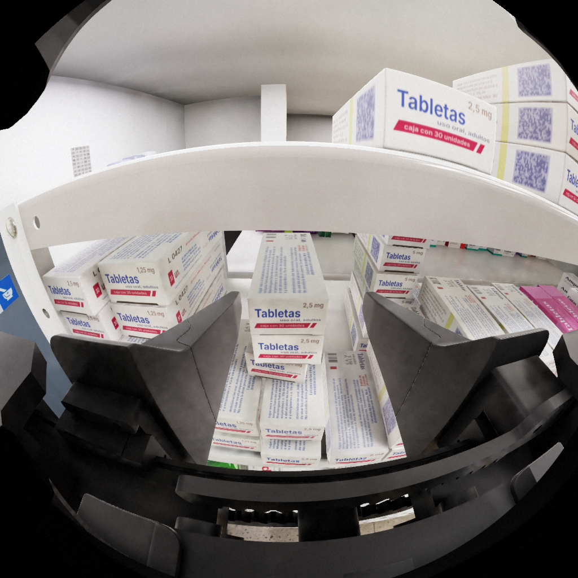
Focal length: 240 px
How much larger is the depth of the spot at pixel column 391, row 62 than that of the carton near column 283, row 408 in cm? Just the number. 91.3
Depth-wise, the spot at pixel column 93, row 255 or the spot at pixel column 509, row 266: which comes first? spot at pixel column 93, row 255
What depth does the camera see the spot at pixel column 374, row 507 at in cm? Just the number. 3.8
What is the distance between the spot at pixel column 391, row 62 and the carton near column 283, row 408, measured point to point in cm? Just the number. 202.7
How far from the spot at pixel column 274, row 364 is the spot at pixel column 374, row 507 in cm? Just the number. 12.8
What depth would a depth sensor at the camera report for the spot at pixel column 275, row 267 in cm? Just the number. 15.6
What depth would a depth sensor at the camera report for the spot at pixel column 468, row 250 in cm? Just the number. 57.8
Roughly how far is the spot at pixel column 509, row 266 from the spot at pixel column 275, row 267 in the actual scene in cm? Just the number. 74.8
